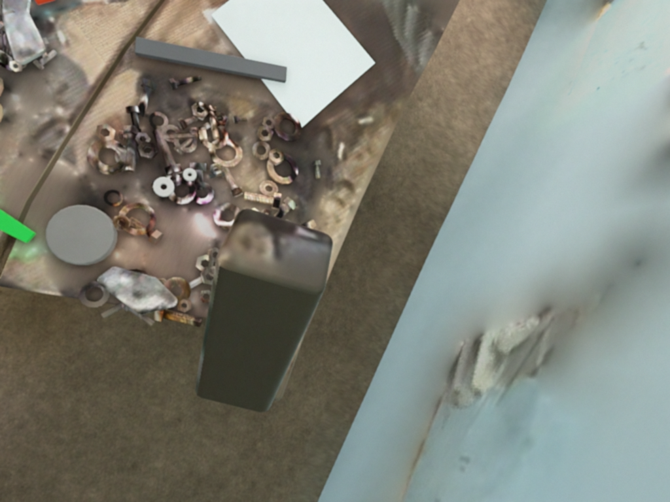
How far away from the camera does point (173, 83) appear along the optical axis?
474 mm

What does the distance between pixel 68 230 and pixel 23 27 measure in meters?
0.215

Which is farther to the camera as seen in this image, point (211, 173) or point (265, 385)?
point (211, 173)

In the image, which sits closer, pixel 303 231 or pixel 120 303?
pixel 303 231

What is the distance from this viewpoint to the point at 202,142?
485mm

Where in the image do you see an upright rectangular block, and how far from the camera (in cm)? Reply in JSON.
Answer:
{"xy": [239, 368], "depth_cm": 38.6}

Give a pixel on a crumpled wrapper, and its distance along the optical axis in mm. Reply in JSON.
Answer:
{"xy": [122, 284], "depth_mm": 435}

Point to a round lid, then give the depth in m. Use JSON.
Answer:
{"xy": [65, 233], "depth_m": 0.420}

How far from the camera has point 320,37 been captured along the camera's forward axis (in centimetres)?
54.4

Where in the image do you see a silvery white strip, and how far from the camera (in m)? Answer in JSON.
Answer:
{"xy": [30, 44], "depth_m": 0.410}

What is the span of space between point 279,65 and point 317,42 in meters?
0.065

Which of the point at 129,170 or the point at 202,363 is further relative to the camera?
the point at 129,170

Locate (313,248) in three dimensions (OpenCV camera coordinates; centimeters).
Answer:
(-1.8, -0.3, 33.4)

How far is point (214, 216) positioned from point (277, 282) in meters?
0.226

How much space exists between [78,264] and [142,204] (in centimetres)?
9.4

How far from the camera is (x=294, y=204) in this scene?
511 millimetres

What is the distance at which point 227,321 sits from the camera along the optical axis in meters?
0.338

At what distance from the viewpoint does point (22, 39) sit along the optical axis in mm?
408

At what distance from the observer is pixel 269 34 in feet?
1.720

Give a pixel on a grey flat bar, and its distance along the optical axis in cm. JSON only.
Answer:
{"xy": [162, 49], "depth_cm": 47.5}

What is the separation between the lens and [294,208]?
51.6cm

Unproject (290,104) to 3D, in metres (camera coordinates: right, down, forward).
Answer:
(-0.061, -0.198, 0.530)
